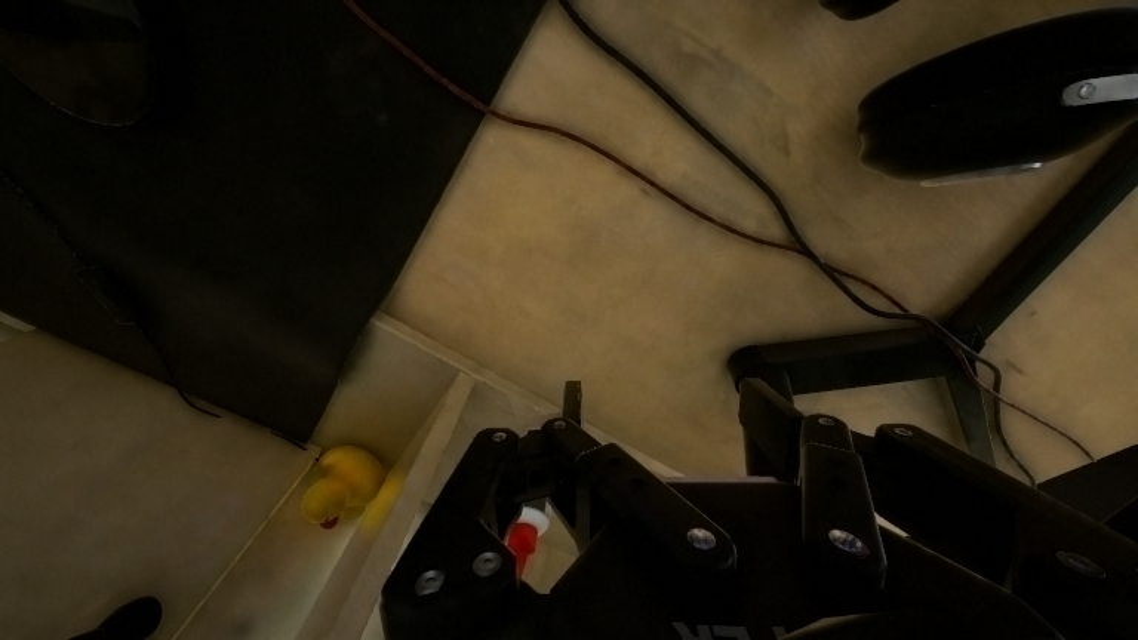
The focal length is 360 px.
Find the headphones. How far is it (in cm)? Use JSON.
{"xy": [1017, 108], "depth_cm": 15.9}
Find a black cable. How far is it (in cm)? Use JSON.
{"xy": [630, 65], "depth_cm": 23.2}
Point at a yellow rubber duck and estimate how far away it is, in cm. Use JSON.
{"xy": [344, 492], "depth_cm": 40.4}
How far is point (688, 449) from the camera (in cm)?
42.5
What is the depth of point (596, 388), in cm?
38.6
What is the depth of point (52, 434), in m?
0.332
